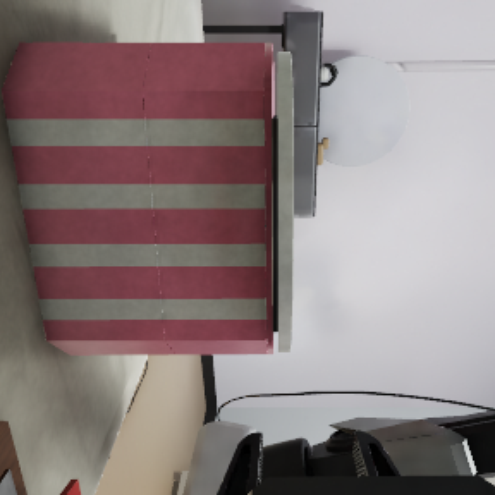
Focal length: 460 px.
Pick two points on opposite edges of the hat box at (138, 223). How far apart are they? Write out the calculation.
Real span ≈ 18.9 cm
Opposite edges: (138, 43), (138, 355)
Span in the image = 355 - 43 = 312 px
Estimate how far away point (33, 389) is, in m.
0.271
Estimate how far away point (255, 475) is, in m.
0.133
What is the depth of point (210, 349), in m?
0.306
